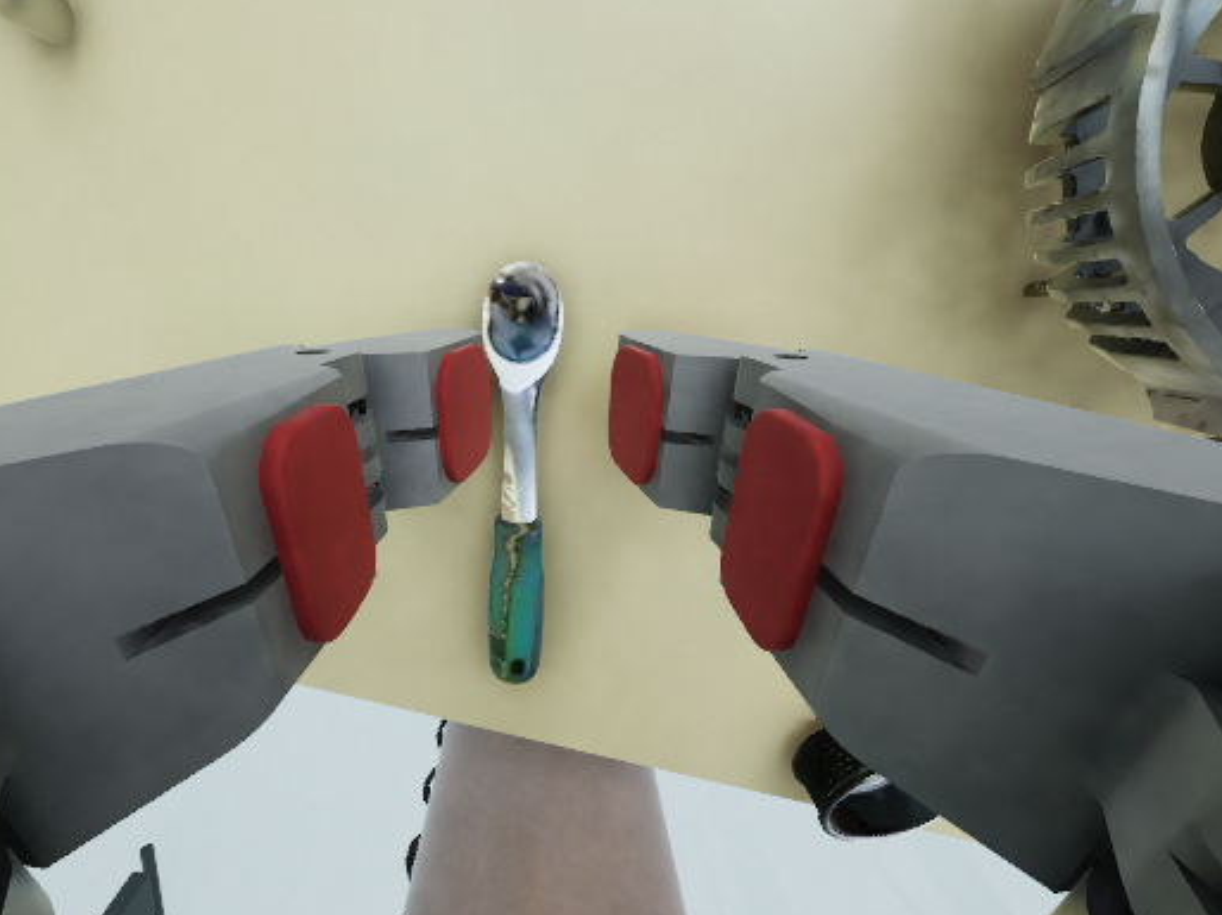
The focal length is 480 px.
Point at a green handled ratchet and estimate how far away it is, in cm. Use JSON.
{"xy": [528, 317], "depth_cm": 13.1}
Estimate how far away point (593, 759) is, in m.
0.279
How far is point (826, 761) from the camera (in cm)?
20.7
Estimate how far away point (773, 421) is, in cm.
6.1
